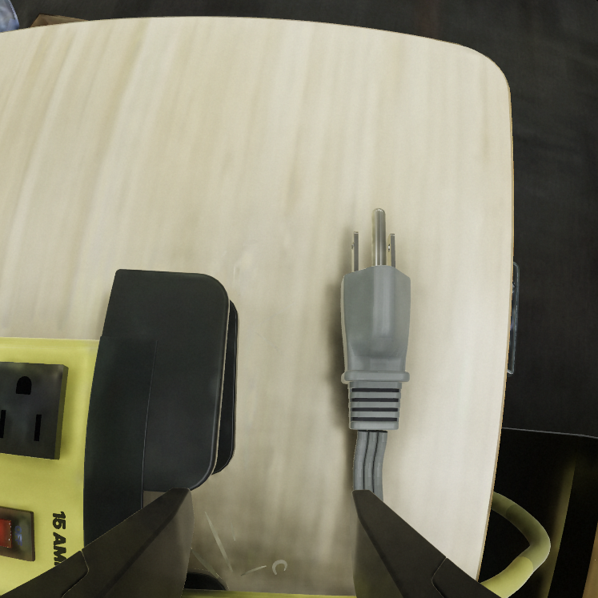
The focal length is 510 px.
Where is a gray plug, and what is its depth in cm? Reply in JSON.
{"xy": [380, 384], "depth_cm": 16.1}
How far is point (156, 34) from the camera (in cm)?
18.8
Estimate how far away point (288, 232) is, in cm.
18.0
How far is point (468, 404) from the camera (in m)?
0.175
